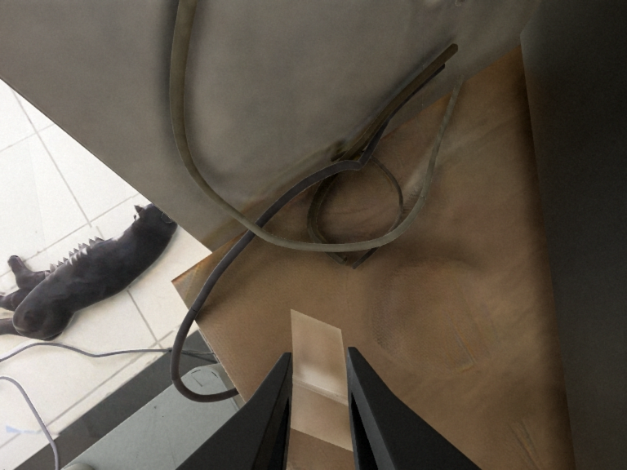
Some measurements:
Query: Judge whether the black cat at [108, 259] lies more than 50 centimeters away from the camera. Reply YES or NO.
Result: YES
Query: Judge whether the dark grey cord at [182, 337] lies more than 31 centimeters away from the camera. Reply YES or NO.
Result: NO
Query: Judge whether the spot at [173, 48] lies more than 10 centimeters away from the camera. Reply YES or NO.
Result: NO
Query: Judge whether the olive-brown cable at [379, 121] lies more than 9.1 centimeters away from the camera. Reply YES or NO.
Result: YES
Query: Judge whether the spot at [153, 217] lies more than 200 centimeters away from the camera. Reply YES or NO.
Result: NO
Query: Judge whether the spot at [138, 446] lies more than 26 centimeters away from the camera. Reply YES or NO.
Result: YES
